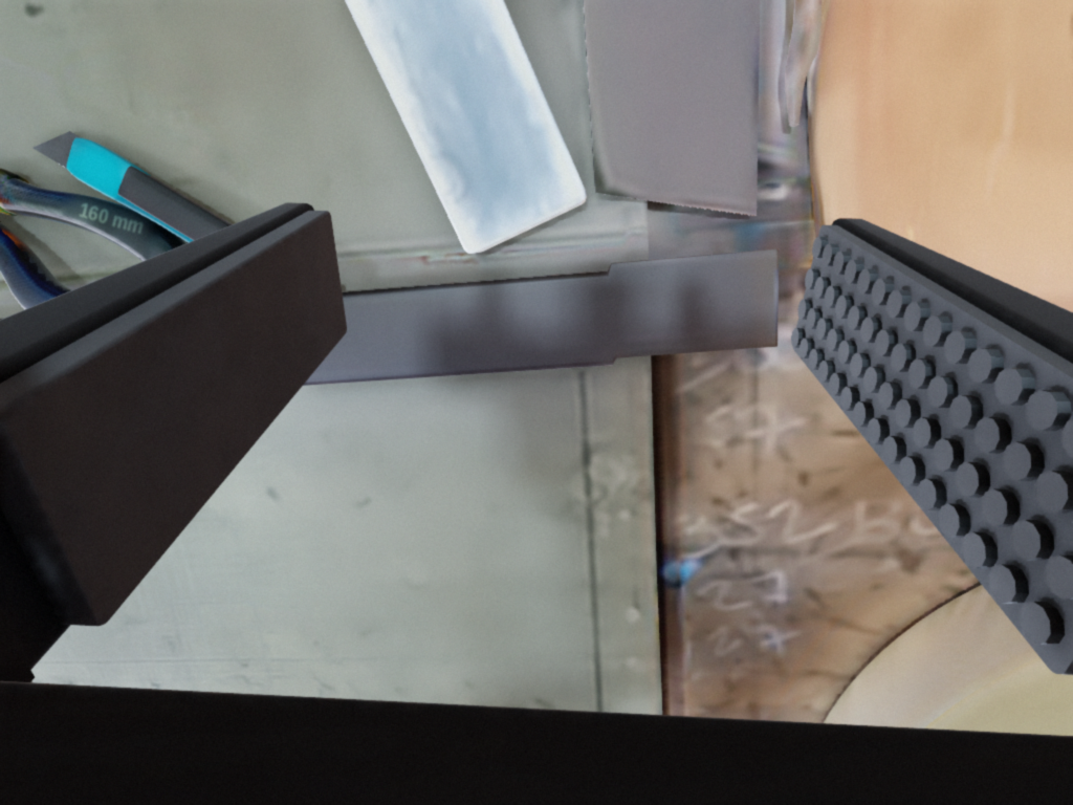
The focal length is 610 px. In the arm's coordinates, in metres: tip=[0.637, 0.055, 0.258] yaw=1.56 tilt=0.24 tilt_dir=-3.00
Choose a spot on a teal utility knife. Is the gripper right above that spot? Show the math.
Teal utility knife: pixel (103, 175)
Where the gripper would land: (577, 243)
Offset right in the picture ~ -0.229 m
Offset up in the picture ~ 0.025 m
Picture right, in the arm's axes = (cos(yaw), sin(yaw)) = (cos(1.56), sin(1.56)) = (0.011, 1.000)
Picture up, in the arm's axes = (-sin(yaw), cos(yaw)) = (-1.000, 0.011)
Move = offset right * picture right + offset up * picture up = -0.229 * (0.011, 1.000) + 0.025 * (-1.000, 0.011) = (-0.028, -0.229) m
New position = tip + move = (0.637, 0.055) + (-0.028, -0.229) = (0.609, -0.174) m
Distance to move = sqrt((-0.028)**2 + (-0.229)**2) = 0.231 m
Lined up (within 0.02 m)? 0.231 >= 0.02, so no
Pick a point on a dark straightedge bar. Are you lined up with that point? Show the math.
Dark straightedge bar: pixel (638, 325)
Where the gripper would land: (577, 243)
Offset right in the picture ~ 0.030 m
Offset up in the picture ~ -0.037 m
Picture right, in the arm's axes = (cos(yaw), sin(yaw)) = (cos(1.56), sin(1.56)) = (0.011, 1.000)
Picture up, in the arm's axes = (-sin(yaw), cos(yaw)) = (-1.000, 0.011)
Move = offset right * picture right + offset up * picture up = 0.030 * (0.011, 1.000) + (-0.037) * (-1.000, 0.011) = (0.037, 0.030) m
New position = tip + move = (0.637, 0.055) + (0.037, 0.030) = (0.674, 0.085) m
Distance to move = sqrt(0.037**2 + 0.030**2) = 0.048 m
Lined up (within 0.02 m)? 0.048 >= 0.02, so no
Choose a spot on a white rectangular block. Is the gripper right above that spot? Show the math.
White rectangular block: pixel (463, 50)
Where the gripper would land: (577, 243)
Offset right in the picture ~ -0.050 m
Offset up in the picture ~ 0.075 m
Picture right, in the arm's axes = (cos(yaw), sin(yaw)) = (cos(1.56), sin(1.56)) = (0.011, 1.000)
Picture up, in the arm's axes = (-sin(yaw), cos(yaw)) = (-1.000, 0.011)
Move = offset right * picture right + offset up * picture up = -0.050 * (0.011, 1.000) + 0.075 * (-1.000, 0.011) = (-0.076, -0.049) m
New position = tip + move = (0.637, 0.055) + (-0.076, -0.049) = (0.561, 0.006) m
Distance to move = sqrt((-0.076)**2 + (-0.049)**2) = 0.090 m
Lined up (within 0.02 m)? 0.090 >= 0.02, so no
